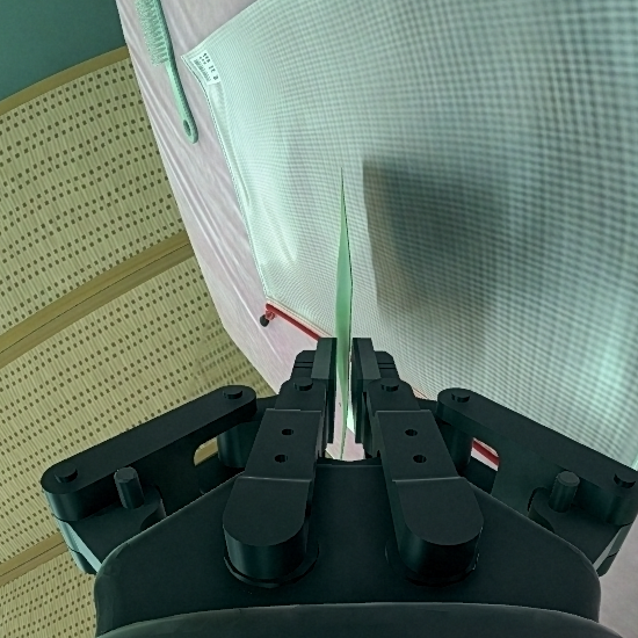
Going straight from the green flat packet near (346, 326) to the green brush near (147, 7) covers 360 mm.
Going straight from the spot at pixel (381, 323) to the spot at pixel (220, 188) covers 235 mm.
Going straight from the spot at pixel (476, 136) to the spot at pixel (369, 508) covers 119 mm.
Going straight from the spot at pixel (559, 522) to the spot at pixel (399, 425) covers 40 mm.
